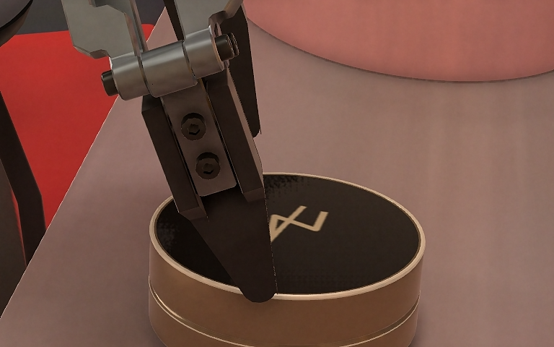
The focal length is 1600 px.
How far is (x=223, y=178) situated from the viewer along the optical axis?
0.360 m

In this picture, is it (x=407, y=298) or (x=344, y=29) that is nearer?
(x=407, y=298)

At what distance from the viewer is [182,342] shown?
1.357ft

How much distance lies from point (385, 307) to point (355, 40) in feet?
0.729

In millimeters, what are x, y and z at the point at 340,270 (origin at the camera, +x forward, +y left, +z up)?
(409, -16, -25)

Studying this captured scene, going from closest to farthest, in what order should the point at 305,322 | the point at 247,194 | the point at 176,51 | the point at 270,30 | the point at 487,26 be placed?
the point at 176,51, the point at 247,194, the point at 305,322, the point at 487,26, the point at 270,30

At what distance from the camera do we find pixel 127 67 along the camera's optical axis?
0.337m

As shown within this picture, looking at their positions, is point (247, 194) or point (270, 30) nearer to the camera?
point (247, 194)

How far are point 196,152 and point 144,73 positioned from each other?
0.091ft

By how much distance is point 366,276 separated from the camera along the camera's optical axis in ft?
1.335

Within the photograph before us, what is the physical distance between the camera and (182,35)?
0.458 m

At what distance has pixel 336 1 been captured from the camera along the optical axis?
0.613 meters

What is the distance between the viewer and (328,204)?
444 mm

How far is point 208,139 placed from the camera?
1.166 ft

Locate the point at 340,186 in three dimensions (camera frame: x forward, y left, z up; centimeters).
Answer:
(45.5, -1.8, -0.4)

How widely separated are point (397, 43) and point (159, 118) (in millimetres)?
267

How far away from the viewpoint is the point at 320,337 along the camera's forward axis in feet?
1.317

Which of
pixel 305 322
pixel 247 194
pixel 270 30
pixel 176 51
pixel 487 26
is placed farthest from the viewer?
pixel 270 30

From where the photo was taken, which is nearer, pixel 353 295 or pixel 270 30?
pixel 353 295

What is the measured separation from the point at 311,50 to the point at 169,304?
23.3 centimetres

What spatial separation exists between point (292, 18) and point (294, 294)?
0.829 feet

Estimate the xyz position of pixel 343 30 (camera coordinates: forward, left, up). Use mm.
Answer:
(615, -26, 55)

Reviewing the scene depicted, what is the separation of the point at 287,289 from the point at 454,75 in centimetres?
23.0
